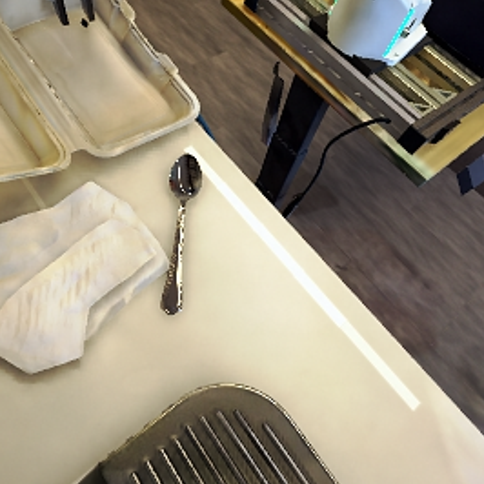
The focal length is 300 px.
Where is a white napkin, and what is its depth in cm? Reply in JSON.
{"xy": [50, 253], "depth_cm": 27.2}
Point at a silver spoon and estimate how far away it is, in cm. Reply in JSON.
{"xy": [188, 175], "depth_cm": 32.5}
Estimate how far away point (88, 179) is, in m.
0.313
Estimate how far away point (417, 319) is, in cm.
125.5
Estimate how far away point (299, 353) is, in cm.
27.2
